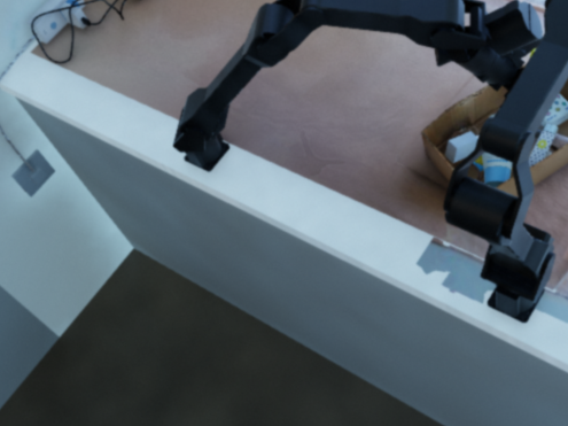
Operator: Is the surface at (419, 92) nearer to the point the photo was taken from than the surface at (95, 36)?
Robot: Yep.
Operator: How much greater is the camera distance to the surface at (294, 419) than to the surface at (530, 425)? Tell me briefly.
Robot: Approximately 0.48 metres.
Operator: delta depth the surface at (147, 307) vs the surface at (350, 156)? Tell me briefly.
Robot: About 0.82 metres.
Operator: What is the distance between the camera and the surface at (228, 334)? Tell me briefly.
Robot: It's 2.11 metres away.
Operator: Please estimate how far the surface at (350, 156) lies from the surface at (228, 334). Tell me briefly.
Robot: Around 0.87 metres, point to point.
